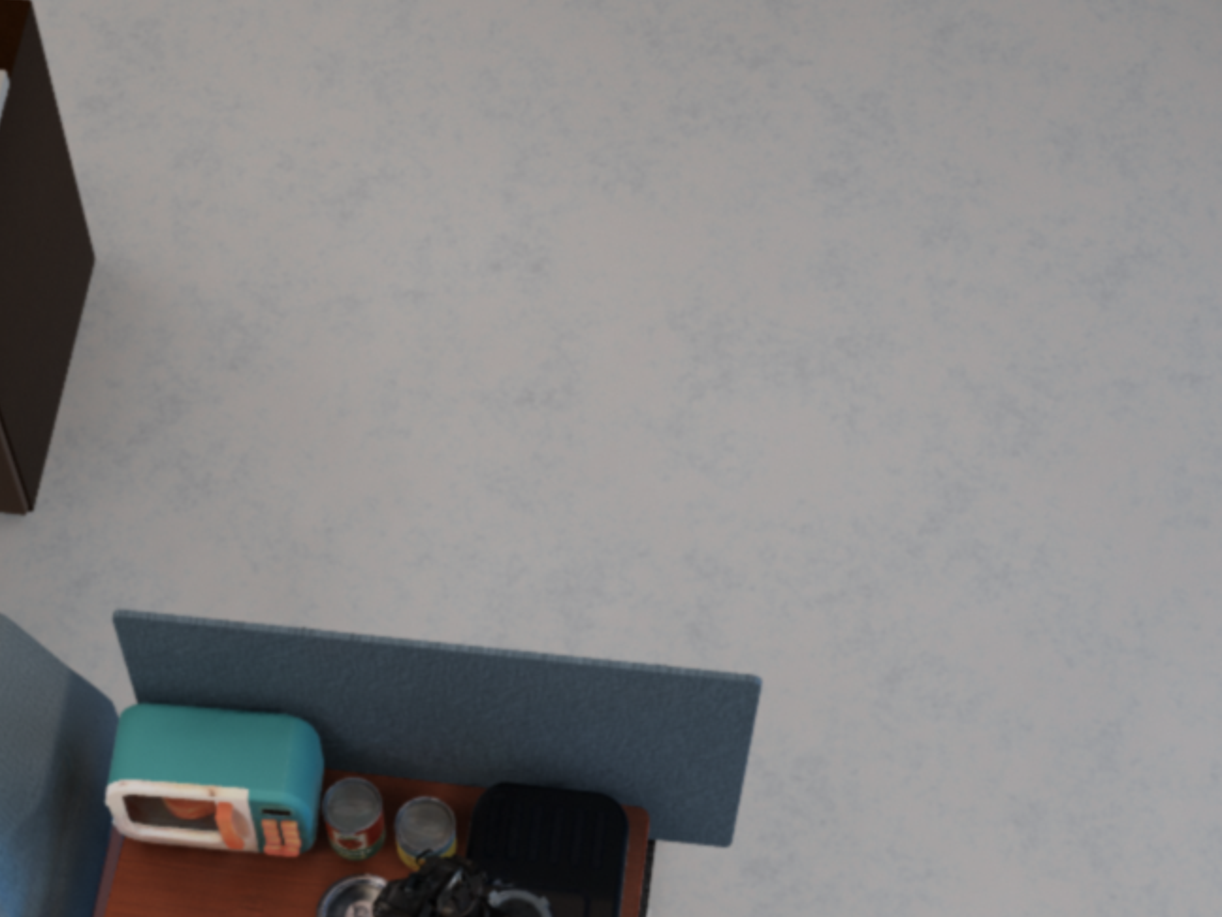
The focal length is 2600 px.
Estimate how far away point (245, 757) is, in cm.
279.4
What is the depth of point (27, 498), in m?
3.869
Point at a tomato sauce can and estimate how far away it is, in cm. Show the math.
Location: (356, 827)
Endpoints: (348, 777), (358, 860)
Span in the image = sqrt((358 - 348)**2 + (860 - 777)**2) = 84 px
Real span ~ 9.8 cm
Distance = focal length * real span / span in the image = 2600 * 9.8 / 84 = 303.3 cm
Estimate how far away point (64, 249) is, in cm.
390.5
